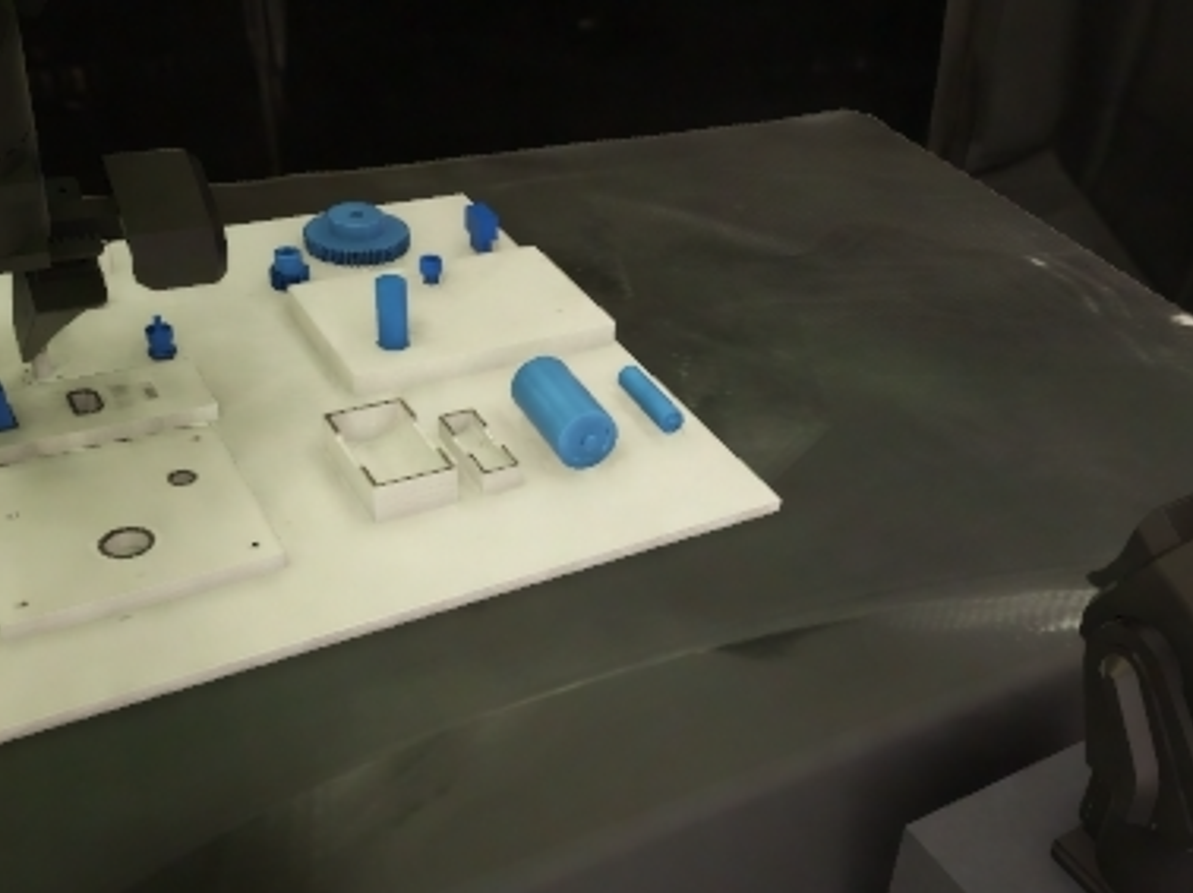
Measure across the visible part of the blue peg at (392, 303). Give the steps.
True size ≈ 3.9 cm
Edges: (392, 275), (392, 350)
Apparent size = 350 - 275 = 75 px
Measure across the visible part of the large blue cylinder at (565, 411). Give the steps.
True size ≈ 3.2 cm
Edges: (539, 432), (590, 391)
Apparent size = √((590 - 539)² + (432 - 391)²) = 65 px
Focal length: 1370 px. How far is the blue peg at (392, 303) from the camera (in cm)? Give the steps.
Depth = focal length · true size / apparent size = 1370 · 3.9 / 75 = 71.2 cm
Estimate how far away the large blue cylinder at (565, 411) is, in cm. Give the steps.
Depth = focal length · true size / apparent size = 1370 · 3.2 / 65 = 67.4 cm
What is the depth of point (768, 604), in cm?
61.8
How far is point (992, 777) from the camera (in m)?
0.624
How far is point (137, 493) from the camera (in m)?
0.605
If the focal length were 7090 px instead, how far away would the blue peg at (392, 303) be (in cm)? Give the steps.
Depth = focal length · true size / apparent size = 7090 · 3.9 / 75 = 368.7 cm
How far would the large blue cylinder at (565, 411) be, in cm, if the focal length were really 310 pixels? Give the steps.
Depth = focal length · true size / apparent size = 310 · 3.2 / 65 = 15.3 cm
